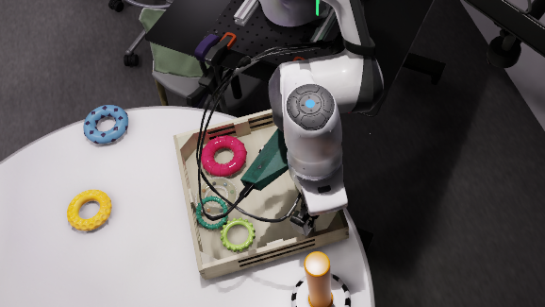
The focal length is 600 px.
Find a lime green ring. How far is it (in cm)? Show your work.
Location: (229, 244)
Endpoints: (221, 241), (254, 227)
Span in pixels = √((254 − 221)² + (241 − 227)²) = 36 px
Physical span ≈ 6.7 cm
Distance from the camera = focal length × physical span / span in pixels = 600 × 6.7 / 36 = 111.7 cm
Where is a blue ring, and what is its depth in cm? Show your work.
Location: (123, 114)
Endpoints: (84, 124), (127, 124)
Span in pixels = 127 − 84 = 43 px
Physical span ≈ 9.3 cm
Distance from the camera = focal length × physical span / span in pixels = 600 × 9.3 / 43 = 129.8 cm
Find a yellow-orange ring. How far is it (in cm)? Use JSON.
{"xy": [84, 227], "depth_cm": 117.0}
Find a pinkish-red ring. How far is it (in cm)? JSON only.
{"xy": [208, 161], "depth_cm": 122.3}
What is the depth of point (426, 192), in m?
2.374
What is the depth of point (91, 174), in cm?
125.8
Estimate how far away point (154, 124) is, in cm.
132.2
